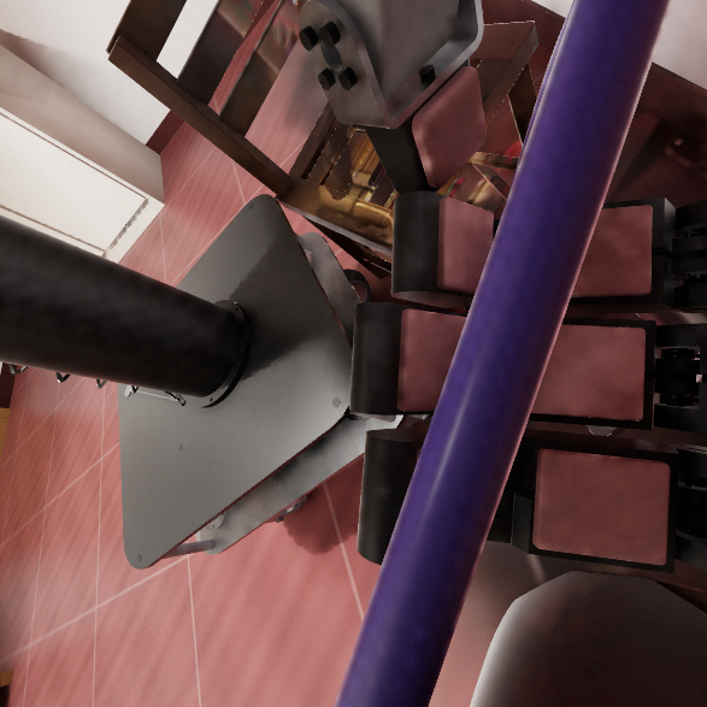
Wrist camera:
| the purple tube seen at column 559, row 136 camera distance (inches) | 0.7 |
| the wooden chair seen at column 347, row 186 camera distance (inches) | 24.2 |
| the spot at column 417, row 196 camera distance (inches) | 3.6 |
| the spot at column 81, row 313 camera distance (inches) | 17.0 |
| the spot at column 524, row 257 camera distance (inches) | 0.7 |
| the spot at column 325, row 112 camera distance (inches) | 27.3 |
